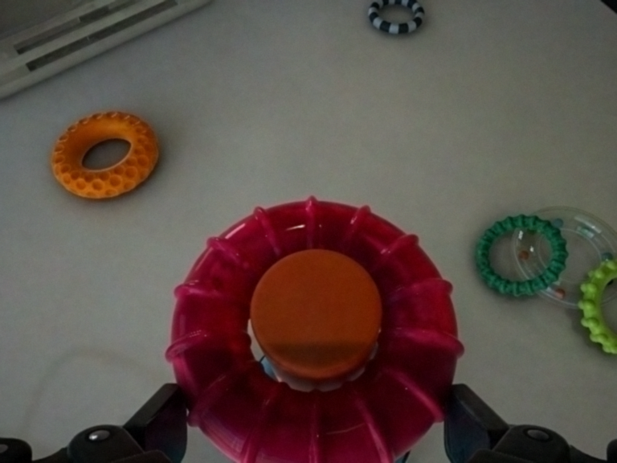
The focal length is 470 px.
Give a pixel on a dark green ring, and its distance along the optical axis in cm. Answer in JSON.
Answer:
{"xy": [550, 277], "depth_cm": 32.3}

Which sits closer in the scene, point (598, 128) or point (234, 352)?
point (234, 352)

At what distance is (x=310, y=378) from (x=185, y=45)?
1.483ft

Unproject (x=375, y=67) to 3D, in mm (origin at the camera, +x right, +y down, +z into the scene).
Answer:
(68, -166, 474)

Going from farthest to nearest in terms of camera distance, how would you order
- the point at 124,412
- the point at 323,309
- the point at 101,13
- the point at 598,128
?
the point at 101,13
the point at 598,128
the point at 124,412
the point at 323,309

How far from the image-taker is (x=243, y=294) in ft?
0.502

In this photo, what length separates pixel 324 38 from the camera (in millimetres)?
499

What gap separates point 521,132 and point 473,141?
4.7cm

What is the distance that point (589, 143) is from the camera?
0.421 meters

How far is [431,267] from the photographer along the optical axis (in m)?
0.155

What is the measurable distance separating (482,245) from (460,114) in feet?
0.482

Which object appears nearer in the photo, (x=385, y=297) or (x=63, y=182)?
(x=385, y=297)

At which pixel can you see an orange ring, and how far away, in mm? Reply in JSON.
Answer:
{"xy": [104, 182], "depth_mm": 378}

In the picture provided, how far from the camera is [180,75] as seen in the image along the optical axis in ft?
1.550

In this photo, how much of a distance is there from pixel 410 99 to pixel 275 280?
0.355 meters

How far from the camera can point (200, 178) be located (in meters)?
0.406

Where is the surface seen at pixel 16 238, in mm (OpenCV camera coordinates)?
(-237, 6, 378)

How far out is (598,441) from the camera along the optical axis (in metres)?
0.297

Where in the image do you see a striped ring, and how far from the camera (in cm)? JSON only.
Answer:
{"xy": [412, 3], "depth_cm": 51.3}

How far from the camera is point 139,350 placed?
33.1cm
